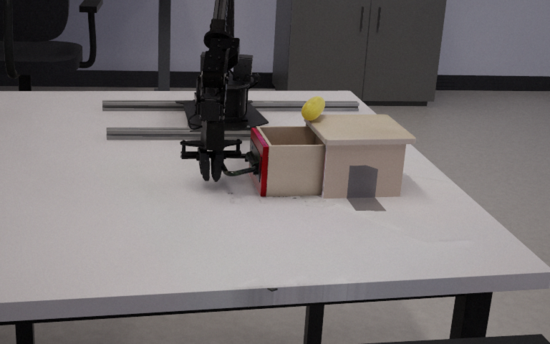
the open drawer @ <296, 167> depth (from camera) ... 1.3 metres
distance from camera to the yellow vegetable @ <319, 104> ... 1.4 metres
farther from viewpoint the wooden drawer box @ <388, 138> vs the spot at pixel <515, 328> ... The spot at pixel <515, 328>
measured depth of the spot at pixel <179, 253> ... 1.1 metres
